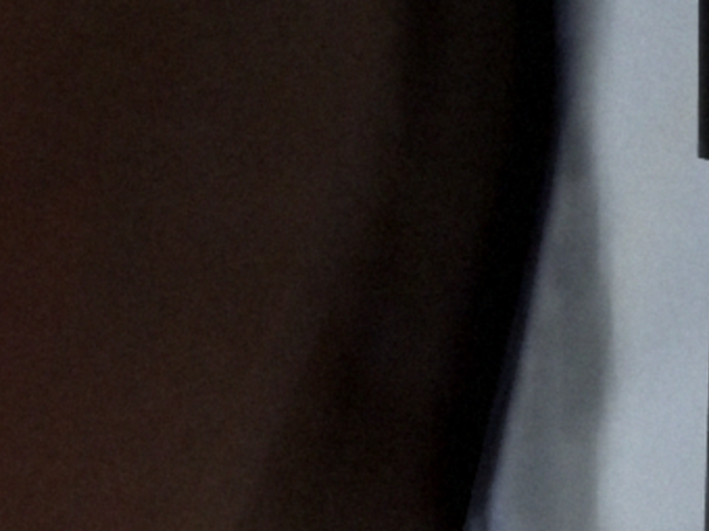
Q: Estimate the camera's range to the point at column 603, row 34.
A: 18.1cm
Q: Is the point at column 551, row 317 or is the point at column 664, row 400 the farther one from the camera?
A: the point at column 664, row 400
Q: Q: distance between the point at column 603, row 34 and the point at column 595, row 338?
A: 3.3cm
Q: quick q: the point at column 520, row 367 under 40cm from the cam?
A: yes
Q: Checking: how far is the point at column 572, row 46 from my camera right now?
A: 17.7cm
